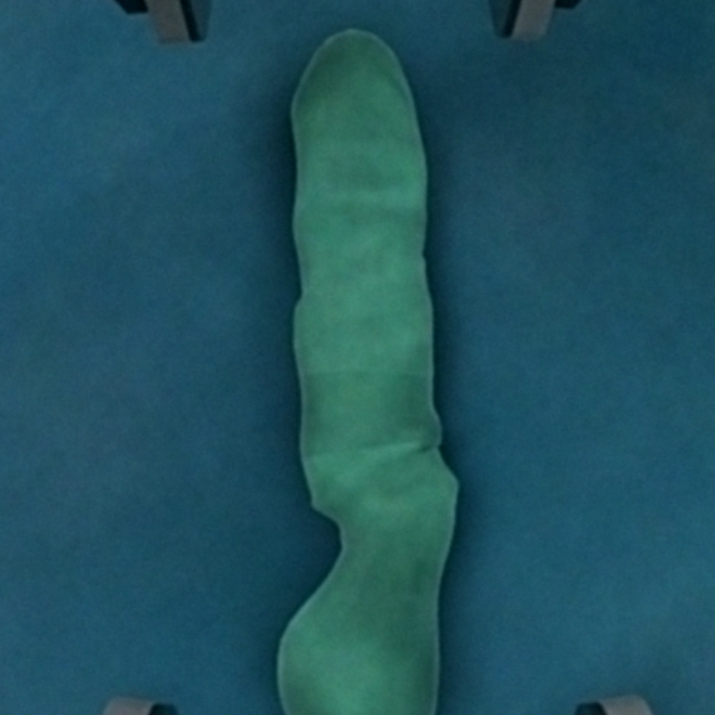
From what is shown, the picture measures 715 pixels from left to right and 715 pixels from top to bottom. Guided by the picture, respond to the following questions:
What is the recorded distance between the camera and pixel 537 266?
133 millimetres

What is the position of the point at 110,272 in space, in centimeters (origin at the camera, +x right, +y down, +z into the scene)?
(-4.7, -1.5, 13.2)

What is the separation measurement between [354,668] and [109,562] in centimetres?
5.1

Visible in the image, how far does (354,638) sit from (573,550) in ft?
0.149

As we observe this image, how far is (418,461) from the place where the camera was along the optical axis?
11.0 centimetres

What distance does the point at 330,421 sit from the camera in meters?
0.111

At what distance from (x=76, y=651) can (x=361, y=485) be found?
0.061 m

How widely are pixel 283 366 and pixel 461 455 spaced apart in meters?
0.035

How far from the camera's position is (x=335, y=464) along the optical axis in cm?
11.0

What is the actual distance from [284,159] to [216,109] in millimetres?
19

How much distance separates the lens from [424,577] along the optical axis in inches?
4.12

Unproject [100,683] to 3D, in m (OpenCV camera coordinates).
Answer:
(-0.045, 0.058, 0.115)

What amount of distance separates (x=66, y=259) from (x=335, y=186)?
0.180 feet

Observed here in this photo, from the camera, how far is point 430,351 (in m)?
0.119

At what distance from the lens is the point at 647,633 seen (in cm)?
11.7

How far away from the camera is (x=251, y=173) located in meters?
0.137

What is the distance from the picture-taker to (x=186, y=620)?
0.118m

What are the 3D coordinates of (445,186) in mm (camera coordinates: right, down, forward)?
(17, -33, 137)
